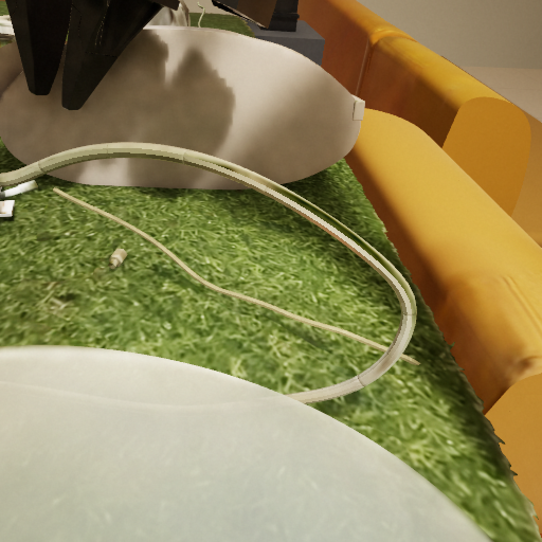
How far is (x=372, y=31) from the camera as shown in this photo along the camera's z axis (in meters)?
1.095

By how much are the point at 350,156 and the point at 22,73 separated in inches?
15.58

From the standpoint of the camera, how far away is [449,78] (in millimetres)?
807

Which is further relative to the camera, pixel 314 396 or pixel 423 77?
pixel 423 77

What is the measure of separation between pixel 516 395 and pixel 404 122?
17.14 inches

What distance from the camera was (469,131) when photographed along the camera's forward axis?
77.3cm

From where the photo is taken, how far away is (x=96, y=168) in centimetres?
29.0

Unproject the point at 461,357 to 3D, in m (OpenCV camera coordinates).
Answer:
(0.150, 0.068, 0.335)

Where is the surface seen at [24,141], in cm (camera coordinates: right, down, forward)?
(-16.0, -8.4, 27.5)

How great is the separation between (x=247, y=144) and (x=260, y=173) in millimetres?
23

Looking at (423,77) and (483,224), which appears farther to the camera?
(423,77)

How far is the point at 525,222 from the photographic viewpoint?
39.65 inches

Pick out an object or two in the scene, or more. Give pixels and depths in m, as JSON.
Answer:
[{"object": "power cord", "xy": [408, 331], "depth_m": 0.159}, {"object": "thin beige wire", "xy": [315, 324], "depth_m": 0.201}]

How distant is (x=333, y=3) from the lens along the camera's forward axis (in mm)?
1416

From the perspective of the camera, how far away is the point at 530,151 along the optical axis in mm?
1343

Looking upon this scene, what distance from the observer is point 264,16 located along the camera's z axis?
20.2 centimetres

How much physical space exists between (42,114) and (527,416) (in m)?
0.397

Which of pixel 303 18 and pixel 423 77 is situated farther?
pixel 303 18
